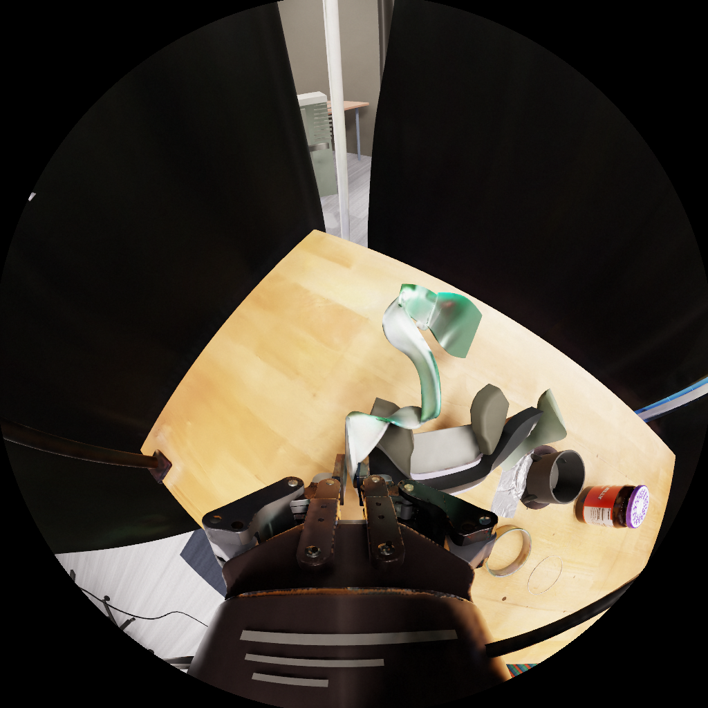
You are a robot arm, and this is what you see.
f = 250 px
**Which one's nearer, the dark container at 590,499 or pixel 388,257? Tell me briefly.**
The dark container at 590,499 is closer.

**Would you say the tape roll at 501,530 or pixel 230,406 is farther from the camera? Tell me briefly.**
Looks like pixel 230,406.

**Work out whether pixel 476,113 or pixel 545,298 is the more distant one. Tell me briefly.**
The farther one is pixel 545,298.

**Report the depth value at pixel 154,536. Tell me briefly.**
It's 407 millimeters away.

**Which object lies further away from the lens, pixel 178,310 or pixel 400,225? Tell me briefly.**
Pixel 400,225 is further.

**How far is the dark container at 590,499 located from the tape roll at 501,530? Tell me briefly.**
I'd say 175 millimeters.

